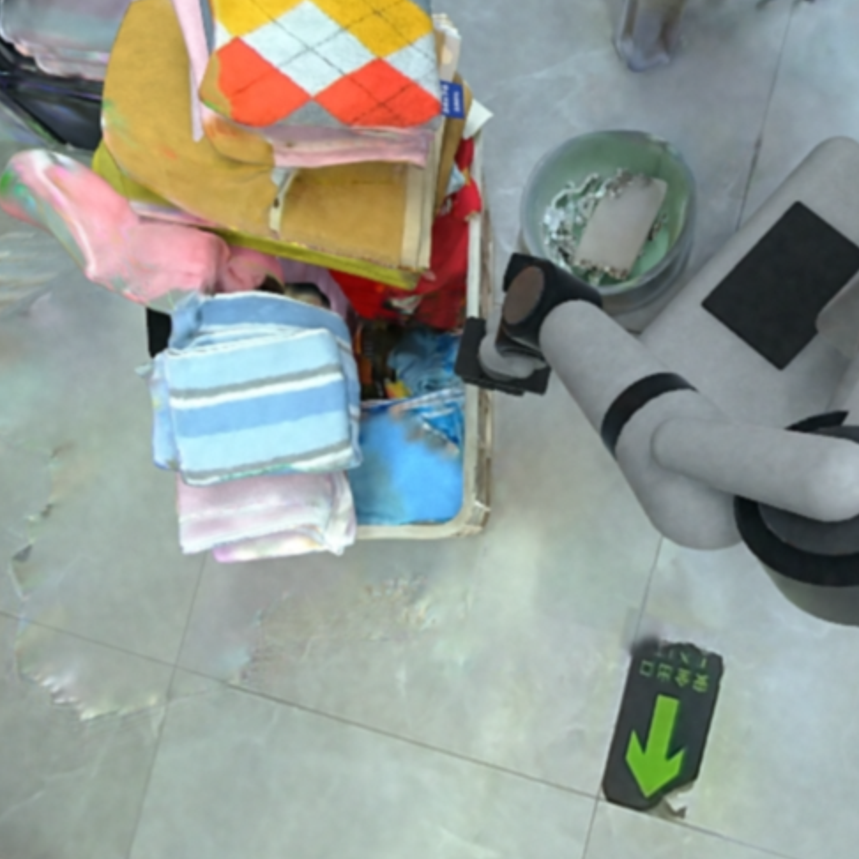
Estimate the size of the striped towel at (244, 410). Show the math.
Physical span ~ 18.3 cm
Edge pixels: (173, 421), (348, 395)
Span in pixels = sqrt((348 - 173)**2 + (421 - 395)**2) = 177 px
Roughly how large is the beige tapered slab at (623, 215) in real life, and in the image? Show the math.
Physical span ~ 20.0 cm
Edge pixels: (594, 277), (643, 176)
Span in pixels = sqrt((643 - 594)**2 + (277 - 176)**2) = 112 px
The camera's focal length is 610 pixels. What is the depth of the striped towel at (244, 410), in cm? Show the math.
Depth = focal length * physical span / span in pixels = 610 * 18.3 / 177 = 63.1 cm
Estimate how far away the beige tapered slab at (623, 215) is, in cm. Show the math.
Depth = focal length * physical span / span in pixels = 610 * 20.0 / 112 = 108.9 cm
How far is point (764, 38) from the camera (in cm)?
108.7
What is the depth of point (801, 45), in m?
1.079
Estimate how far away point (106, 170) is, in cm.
67.5
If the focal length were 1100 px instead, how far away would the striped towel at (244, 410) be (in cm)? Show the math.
Depth = focal length * physical span / span in pixels = 1100 * 18.3 / 177 = 113.7 cm
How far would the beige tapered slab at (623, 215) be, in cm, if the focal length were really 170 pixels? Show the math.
Depth = focal length * physical span / span in pixels = 170 * 20.0 / 112 = 30.4 cm
